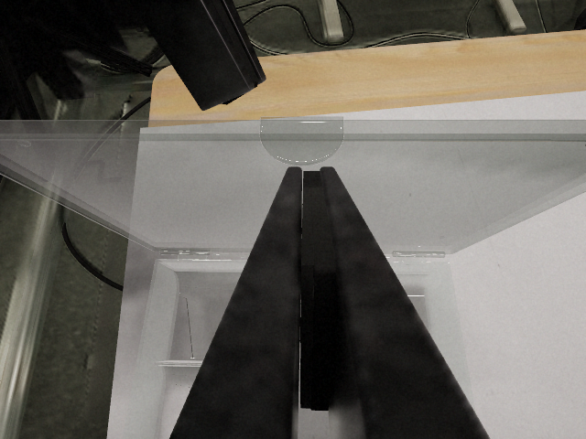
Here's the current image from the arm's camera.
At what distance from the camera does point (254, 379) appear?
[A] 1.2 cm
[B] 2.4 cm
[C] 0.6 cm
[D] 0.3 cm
[B] 2.4 cm
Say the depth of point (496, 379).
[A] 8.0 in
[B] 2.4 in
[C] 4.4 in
[A] 8.0 in
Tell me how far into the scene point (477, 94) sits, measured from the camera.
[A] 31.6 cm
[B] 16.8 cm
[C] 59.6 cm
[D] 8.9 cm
[A] 31.6 cm
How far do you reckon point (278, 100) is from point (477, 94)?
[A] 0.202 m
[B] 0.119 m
[A] 0.202 m
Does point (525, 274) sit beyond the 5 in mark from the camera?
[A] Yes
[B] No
[A] Yes
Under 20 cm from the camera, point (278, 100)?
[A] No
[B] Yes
[A] No
